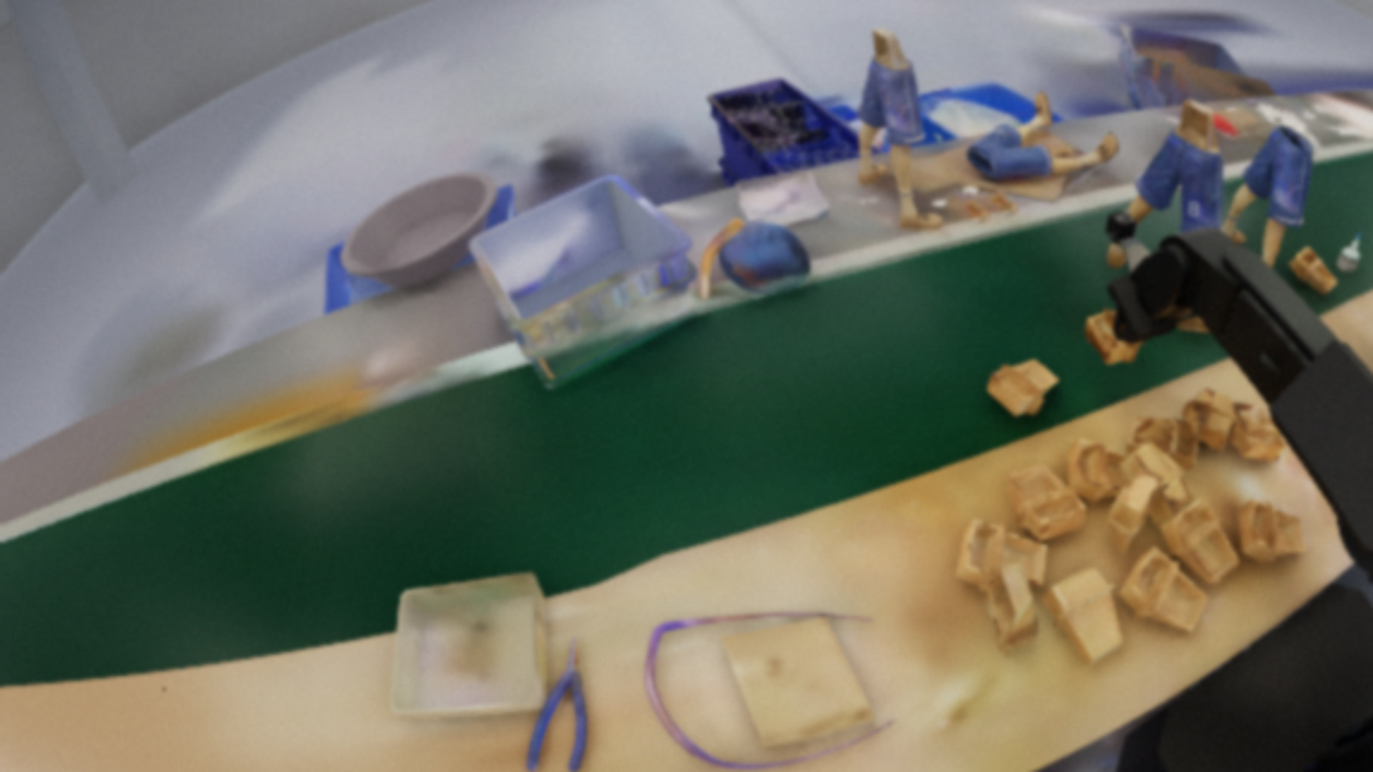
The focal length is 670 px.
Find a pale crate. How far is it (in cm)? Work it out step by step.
Position in the image: (588, 308)
Opposite edges: (503, 318), (680, 229)
Size in the image = √((680 − 503)² + (318 − 229)²) = 198 px
True size ≈ 26.8 cm
Depth = focal length × true size ÷ size in the image = 670 × 26.8 ÷ 198 = 90.7 cm
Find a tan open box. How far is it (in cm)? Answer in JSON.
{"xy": [1261, 543], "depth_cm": 55.2}
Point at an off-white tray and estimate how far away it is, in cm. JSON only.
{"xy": [437, 643], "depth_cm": 62.9}
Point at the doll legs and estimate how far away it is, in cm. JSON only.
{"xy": [1290, 181], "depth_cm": 74.6}
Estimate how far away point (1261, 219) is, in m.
1.024
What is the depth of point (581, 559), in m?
0.711
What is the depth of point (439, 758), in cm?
53.7
